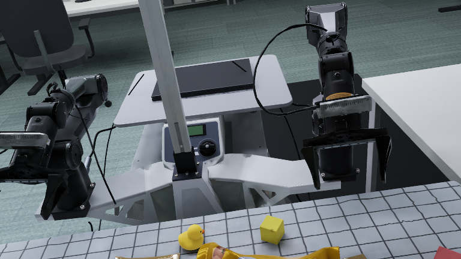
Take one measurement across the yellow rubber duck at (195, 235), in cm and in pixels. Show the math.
True size: about 5.3 cm
Edges: (181, 247), (203, 229)
Apparent size = sqrt((203 - 181)^2 + (247 - 229)^2) = 28 px
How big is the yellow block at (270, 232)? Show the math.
True size: about 4.8 cm
Edges: (268, 242), (275, 217)
Apparent size = sqrt((275 - 268)^2 + (242 - 217)^2) = 26 px
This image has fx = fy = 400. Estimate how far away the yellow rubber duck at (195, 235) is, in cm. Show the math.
Depth = focal length * true size / apparent size = 400 * 5.3 / 28 = 75.7 cm
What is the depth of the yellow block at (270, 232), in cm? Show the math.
Depth = focal length * true size / apparent size = 400 * 4.8 / 26 = 73.8 cm
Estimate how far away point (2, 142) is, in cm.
68.5
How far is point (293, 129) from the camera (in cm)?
262.9
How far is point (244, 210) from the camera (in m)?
0.85
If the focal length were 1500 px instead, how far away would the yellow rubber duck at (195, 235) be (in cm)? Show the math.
Depth = focal length * true size / apparent size = 1500 * 5.3 / 28 = 283.9 cm
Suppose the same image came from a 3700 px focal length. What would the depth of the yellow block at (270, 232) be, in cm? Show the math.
Depth = focal length * true size / apparent size = 3700 * 4.8 / 26 = 683.1 cm
